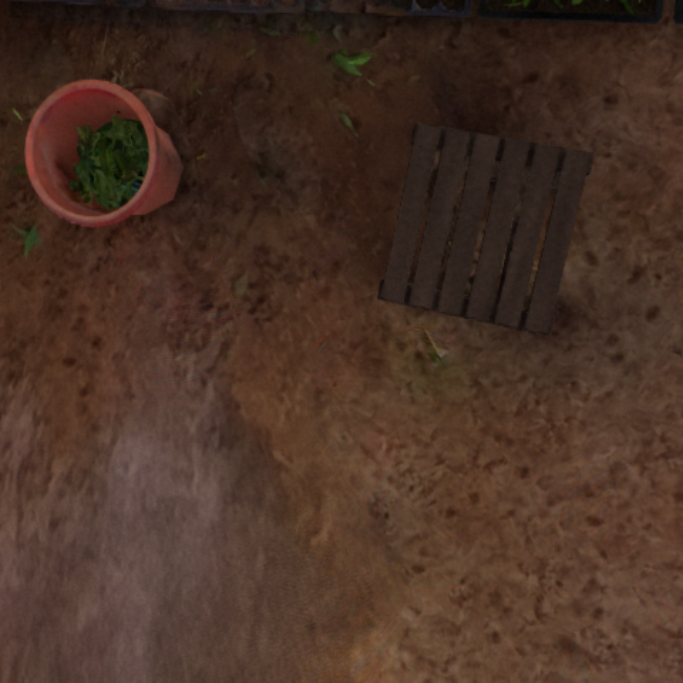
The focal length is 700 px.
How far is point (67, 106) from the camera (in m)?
1.111
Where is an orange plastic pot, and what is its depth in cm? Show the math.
Pixel: (44, 147)
Edge pixels: (63, 85), (128, 216)
Size in pixels = √((128 - 63)² + (216 - 85)²) = 146 px
Real size ≈ 22.4 cm
Distance = focal length × real size / size in pixels = 700 × 22.4 / 146 = 107.4 cm
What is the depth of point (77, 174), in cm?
116.5
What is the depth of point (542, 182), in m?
0.962
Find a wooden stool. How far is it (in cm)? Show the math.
Pixel: (468, 152)
Edge pixels: (466, 318), (504, 138)
Size in pixels = √((504 - 466)² + (318 - 138)²) = 184 px
Real size ≈ 25.6 cm
Distance = focal length × real size / size in pixels = 700 × 25.6 / 184 = 97.4 cm
